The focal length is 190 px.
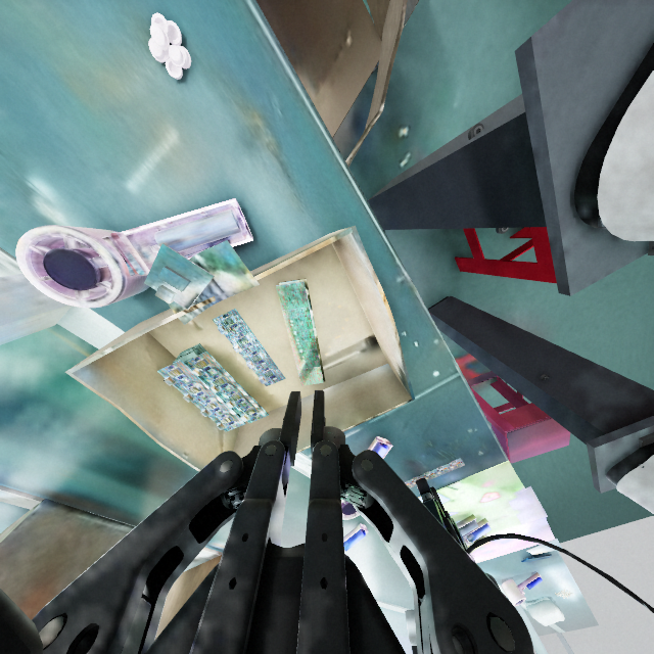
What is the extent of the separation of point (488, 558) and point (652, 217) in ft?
3.522

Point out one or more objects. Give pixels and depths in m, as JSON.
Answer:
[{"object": "small teal circuit board", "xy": [192, 283], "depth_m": 0.117}, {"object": "circuit board strip", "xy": [309, 365], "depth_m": 0.254}]

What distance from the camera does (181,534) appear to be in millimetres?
70

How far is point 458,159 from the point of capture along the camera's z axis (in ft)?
0.997

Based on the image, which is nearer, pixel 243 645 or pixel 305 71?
pixel 243 645

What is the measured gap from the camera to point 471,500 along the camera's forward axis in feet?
1.529

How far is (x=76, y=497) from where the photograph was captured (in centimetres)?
37.3

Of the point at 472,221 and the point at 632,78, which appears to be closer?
the point at 632,78

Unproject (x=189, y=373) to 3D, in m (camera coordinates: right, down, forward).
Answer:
(-0.149, 0.051, 0.210)

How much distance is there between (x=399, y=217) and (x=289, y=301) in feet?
1.930

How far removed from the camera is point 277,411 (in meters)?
0.285

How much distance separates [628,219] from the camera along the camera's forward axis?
6.00 inches

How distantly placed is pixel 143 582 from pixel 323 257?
0.213 m

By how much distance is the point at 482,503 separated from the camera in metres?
0.477

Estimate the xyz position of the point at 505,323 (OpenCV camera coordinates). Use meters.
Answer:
(0.652, -0.013, 0.707)

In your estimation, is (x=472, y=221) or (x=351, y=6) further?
(x=351, y=6)

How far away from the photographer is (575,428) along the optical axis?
0.483 meters
